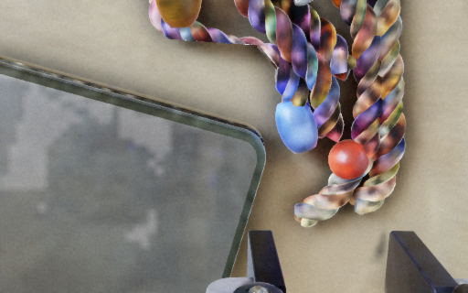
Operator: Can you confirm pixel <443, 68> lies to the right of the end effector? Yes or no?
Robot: Yes.
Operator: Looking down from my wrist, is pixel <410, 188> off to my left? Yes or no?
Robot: No.
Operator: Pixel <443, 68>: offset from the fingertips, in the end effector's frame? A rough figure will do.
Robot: Move the gripper 6 centimetres to the right, 5 centimetres up and 6 centimetres forward.
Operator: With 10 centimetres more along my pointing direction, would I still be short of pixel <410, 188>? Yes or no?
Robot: No.
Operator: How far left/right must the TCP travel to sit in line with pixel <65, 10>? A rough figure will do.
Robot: It comes to 9 centimetres to the left.
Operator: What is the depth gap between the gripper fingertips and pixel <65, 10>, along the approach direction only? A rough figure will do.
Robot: Roughly 6 centimetres.
